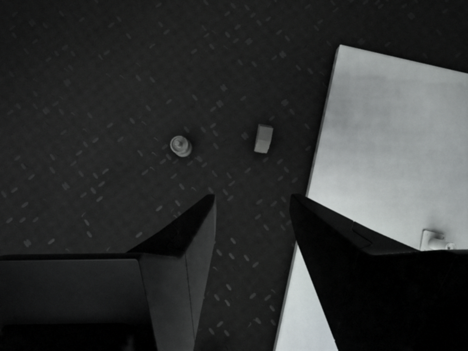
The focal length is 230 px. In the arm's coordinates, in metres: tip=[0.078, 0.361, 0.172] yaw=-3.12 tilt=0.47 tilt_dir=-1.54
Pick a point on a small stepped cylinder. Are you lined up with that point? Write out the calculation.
Small stepped cylinder: at (182, 146)
Spot straight below the gripper: (244, 198)
Error right in the picture ≈ -0.047 m
Error up in the picture ≈ 0.039 m
Picture right, in the arm's axes = (cos(yaw), sin(yaw)) = (cos(-3.12), sin(-3.12)) = (-1.000, -0.022)
Picture up, in the arm's axes = (-sin(yaw), cos(yaw)) = (0.022, -1.000)
Move = error right × picture right + error up × picture up = -0.047 × (-1.000, -0.022) + 0.039 × (0.022, -1.000) = (0.048, -0.038) m
Target = tip + move = (0.078, 0.361) + (0.048, -0.038) = (0.126, 0.323) m
Length of the move = √(0.048² + (-0.038)²) = 0.061 m
Lined up (within 0.02 m)? 0.061 ≥ 0.02, so no
